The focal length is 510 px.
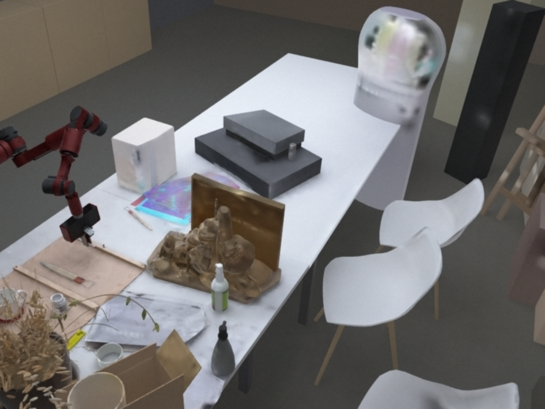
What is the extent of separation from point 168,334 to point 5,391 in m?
0.551

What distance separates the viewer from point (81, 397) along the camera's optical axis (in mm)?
1379

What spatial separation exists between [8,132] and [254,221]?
1.110m

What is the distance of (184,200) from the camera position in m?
2.485

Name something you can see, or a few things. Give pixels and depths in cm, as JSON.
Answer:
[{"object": "white spray bottle", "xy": [218, 296], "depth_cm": 189.0}, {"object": "potted dried plant", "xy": [33, 376], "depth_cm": 131.8}, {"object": "dark grey block", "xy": [246, 166], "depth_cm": 263.4}, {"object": "brown sculpted model", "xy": [251, 268], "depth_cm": 201.8}]

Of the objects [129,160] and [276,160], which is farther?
[276,160]

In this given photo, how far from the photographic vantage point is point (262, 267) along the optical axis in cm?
205.9

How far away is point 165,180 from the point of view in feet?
8.688

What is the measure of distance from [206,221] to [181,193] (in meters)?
0.578

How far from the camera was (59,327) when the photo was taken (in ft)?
6.047

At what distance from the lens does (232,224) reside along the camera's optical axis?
6.754 feet

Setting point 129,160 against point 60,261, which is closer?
point 60,261

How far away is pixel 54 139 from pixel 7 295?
651 millimetres

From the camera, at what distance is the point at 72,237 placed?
6.580ft

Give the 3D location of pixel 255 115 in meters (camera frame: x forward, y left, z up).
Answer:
(2.861, 0.097, 0.498)

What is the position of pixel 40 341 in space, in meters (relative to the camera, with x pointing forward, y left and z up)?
(1.470, 0.671, -0.396)

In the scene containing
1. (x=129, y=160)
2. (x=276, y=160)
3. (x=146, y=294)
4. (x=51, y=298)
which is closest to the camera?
(x=51, y=298)

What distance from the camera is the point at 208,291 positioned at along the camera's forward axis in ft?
6.618
